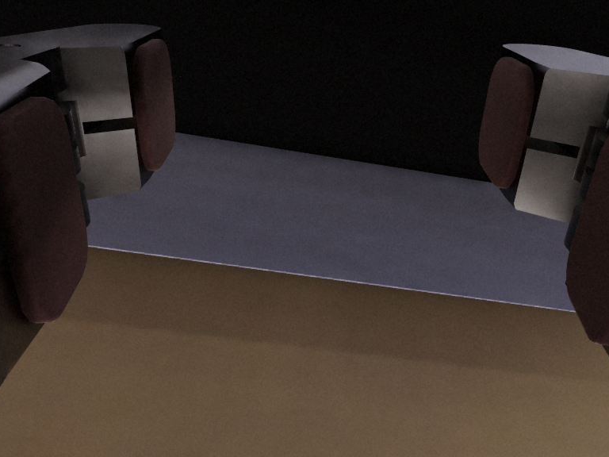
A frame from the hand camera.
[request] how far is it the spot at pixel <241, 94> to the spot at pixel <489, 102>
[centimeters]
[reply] 18.9 cm
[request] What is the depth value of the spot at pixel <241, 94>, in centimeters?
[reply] 29.8 cm
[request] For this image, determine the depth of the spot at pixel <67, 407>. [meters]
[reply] 0.255 m
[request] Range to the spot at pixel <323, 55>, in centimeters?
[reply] 28.5 cm
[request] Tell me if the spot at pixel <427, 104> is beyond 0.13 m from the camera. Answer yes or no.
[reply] yes
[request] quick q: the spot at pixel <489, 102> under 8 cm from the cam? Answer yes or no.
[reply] no
